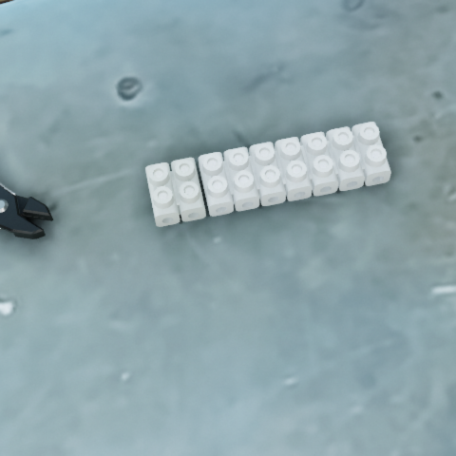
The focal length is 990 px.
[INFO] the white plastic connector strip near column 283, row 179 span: 7.5 cm.
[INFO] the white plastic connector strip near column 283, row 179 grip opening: 2.6 cm.
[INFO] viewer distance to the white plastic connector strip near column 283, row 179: 40.1 cm.
